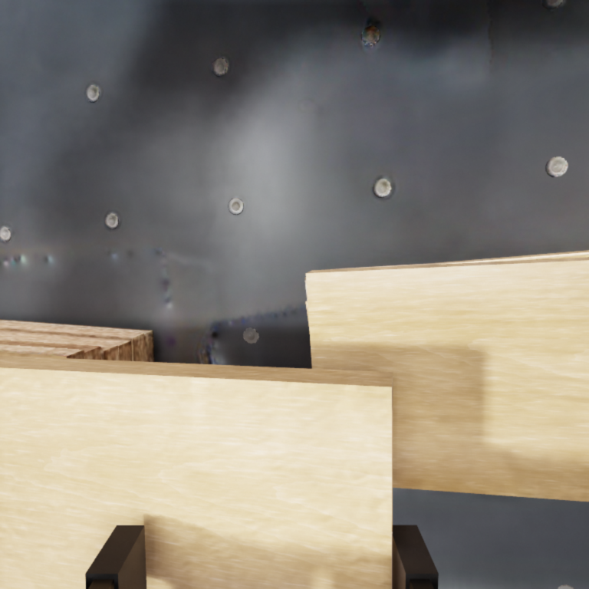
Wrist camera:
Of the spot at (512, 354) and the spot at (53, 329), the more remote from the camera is the spot at (53, 329).
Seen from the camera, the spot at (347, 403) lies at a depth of 4 inches.
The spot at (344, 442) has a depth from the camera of 4 inches.
